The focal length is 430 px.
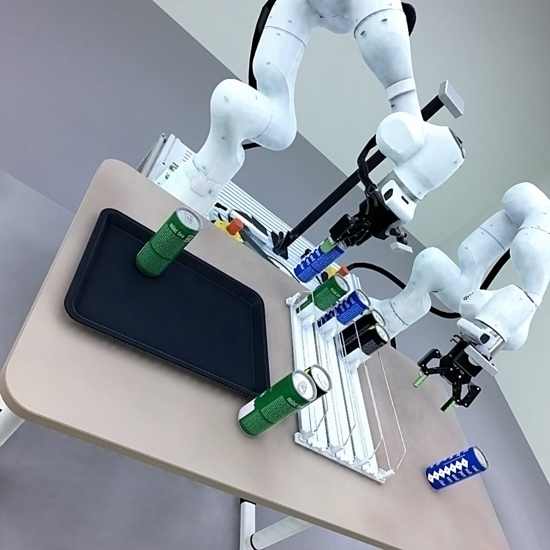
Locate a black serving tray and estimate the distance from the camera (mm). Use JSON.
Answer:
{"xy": [228, 347], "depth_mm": 803}

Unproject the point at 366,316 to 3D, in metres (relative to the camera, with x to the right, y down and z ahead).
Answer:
(0.224, 0.101, 1.067)

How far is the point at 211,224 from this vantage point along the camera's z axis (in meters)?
1.040

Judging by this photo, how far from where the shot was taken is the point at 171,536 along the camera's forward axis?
56.77 inches

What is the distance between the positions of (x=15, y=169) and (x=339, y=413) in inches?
73.07

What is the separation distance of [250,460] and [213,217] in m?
0.883

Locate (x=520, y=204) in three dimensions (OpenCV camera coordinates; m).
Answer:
(0.709, -0.203, 1.252)

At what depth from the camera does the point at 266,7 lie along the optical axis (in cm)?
104.4

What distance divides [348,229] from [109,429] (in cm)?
63.8

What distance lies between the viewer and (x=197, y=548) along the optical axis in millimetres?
1480

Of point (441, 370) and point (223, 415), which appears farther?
point (441, 370)

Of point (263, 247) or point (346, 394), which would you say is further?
point (263, 247)

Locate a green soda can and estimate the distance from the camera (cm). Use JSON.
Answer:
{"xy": [322, 292], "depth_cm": 99.5}

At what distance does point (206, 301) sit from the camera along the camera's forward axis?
84.1 centimetres

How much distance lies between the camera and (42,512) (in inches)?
48.57

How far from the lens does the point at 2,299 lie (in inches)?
60.69

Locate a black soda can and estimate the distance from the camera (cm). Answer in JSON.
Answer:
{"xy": [375, 333], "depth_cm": 101.0}

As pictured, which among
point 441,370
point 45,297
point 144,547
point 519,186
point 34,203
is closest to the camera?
point 45,297

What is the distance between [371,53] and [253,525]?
63.71 inches

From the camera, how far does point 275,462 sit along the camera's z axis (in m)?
0.712
